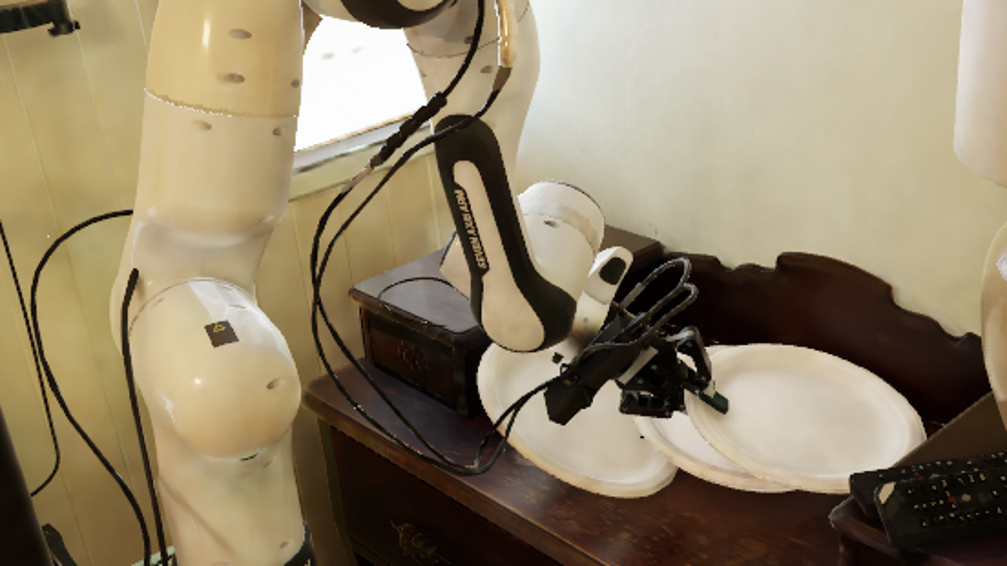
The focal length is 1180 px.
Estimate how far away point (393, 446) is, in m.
1.452
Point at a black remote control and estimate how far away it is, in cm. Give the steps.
Pixel: (1000, 504)
Edges: (967, 471), (977, 534)
Size in the image = √((977 − 967)² + (534 − 471)²) = 64 px
True size ≈ 5.5 cm
Distance from the camera = focal length × true size / size in the image = 1180 × 5.5 / 64 = 101.4 cm
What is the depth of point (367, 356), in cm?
162.9
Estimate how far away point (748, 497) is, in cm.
128.6
